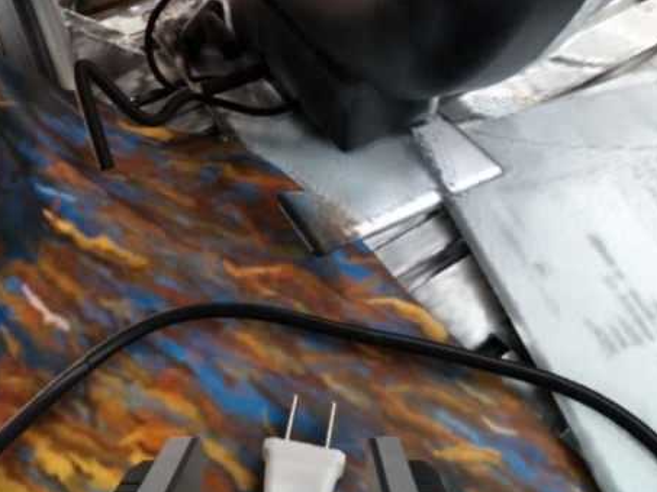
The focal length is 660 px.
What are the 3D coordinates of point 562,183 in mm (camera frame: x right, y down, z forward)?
(99, -27, 282)

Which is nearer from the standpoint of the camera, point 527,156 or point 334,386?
point 334,386

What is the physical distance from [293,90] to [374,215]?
8.1cm

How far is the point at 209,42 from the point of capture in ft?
1.128

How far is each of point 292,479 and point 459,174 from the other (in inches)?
5.70

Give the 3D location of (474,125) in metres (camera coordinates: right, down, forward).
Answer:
(0.068, -0.056, 0.305)

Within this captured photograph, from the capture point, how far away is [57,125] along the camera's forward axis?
0.935 feet

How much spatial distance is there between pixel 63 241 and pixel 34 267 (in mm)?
15

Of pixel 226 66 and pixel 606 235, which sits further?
pixel 226 66

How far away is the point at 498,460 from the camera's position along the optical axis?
21.6 cm

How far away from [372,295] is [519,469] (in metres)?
0.078

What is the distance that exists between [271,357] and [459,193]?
10.5cm

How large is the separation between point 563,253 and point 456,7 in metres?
0.109

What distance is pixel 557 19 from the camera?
204 mm

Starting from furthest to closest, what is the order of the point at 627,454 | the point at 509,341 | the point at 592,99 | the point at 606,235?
the point at 592,99 → the point at 606,235 → the point at 509,341 → the point at 627,454

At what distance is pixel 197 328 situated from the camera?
24.2cm

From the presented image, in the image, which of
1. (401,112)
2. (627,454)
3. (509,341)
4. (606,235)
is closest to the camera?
(627,454)

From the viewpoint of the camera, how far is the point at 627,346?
0.768ft

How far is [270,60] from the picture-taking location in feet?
1.048

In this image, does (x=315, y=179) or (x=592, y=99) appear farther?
(x=592, y=99)

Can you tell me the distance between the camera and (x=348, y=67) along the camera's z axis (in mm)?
268

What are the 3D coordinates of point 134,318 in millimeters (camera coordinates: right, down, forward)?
(-72, 26, 245)

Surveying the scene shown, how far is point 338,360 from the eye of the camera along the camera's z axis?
0.776 feet
